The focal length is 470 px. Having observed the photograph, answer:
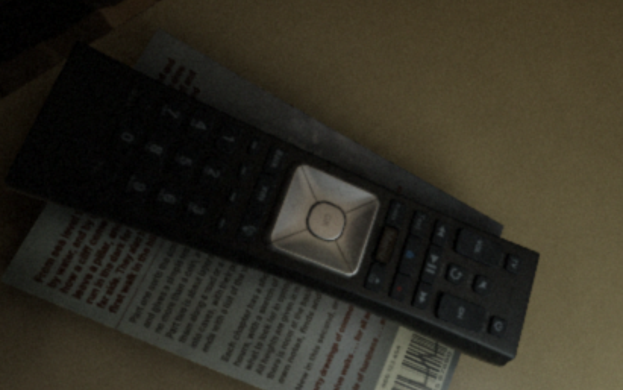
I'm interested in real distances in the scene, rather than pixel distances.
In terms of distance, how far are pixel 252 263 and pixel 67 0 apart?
1.854ft

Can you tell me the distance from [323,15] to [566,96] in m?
0.15

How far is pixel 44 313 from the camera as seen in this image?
0.19 meters

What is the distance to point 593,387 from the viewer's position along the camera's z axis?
0.25 metres

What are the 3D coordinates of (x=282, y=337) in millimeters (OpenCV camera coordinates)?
(-11, 55, 181)

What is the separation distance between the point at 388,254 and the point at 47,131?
115mm

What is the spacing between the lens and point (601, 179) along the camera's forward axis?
0.28 m

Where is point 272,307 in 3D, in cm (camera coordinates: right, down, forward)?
(-1.5, 4.4, 18.2)

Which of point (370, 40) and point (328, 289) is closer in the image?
point (328, 289)

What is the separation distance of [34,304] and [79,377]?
0.108ft

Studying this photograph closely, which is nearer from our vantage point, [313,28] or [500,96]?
[313,28]

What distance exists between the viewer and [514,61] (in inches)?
10.79

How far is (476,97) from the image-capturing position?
262 mm

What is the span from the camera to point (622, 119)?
28.9 centimetres

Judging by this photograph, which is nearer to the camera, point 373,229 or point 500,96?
point 373,229

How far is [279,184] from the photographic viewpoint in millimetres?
168

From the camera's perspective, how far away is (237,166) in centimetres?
16.5

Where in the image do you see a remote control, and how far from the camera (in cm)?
(165, 167), 15.9 cm
